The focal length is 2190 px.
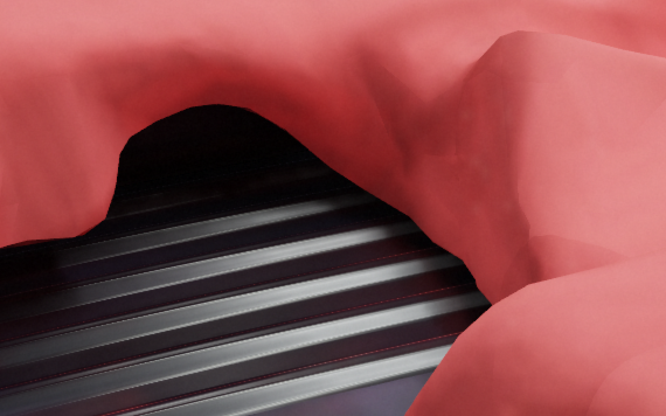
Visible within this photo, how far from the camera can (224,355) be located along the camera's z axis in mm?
393

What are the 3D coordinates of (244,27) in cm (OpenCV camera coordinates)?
(-1.7, -3.5, 42.1)

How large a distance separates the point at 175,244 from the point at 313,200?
32 mm

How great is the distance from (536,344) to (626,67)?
0.108 meters

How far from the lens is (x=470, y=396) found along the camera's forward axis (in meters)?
0.299

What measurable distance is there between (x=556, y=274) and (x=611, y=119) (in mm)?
33

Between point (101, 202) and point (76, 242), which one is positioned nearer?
point (101, 202)

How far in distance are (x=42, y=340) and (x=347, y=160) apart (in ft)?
0.252

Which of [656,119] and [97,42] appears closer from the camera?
[656,119]

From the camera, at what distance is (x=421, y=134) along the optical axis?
1.410ft

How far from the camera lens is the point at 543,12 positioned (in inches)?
17.52

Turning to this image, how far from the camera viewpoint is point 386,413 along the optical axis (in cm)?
37.3

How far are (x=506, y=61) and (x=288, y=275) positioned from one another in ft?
0.204

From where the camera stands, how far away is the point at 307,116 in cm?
43.2

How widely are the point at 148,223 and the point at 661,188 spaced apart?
0.400 feet

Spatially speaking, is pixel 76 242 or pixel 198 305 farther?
pixel 76 242

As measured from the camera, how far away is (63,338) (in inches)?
15.77

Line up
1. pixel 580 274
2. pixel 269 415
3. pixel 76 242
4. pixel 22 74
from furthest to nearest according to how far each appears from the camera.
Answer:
1. pixel 76 242
2. pixel 22 74
3. pixel 269 415
4. pixel 580 274

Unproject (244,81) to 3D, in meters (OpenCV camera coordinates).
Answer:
(-0.017, -0.024, 0.421)

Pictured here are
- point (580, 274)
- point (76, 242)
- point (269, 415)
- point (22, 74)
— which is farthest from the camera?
point (76, 242)

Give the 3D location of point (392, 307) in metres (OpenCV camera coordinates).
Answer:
(0.011, 0.019, 0.406)

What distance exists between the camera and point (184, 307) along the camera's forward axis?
40.9 centimetres

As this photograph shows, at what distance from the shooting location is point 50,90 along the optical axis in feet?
1.318
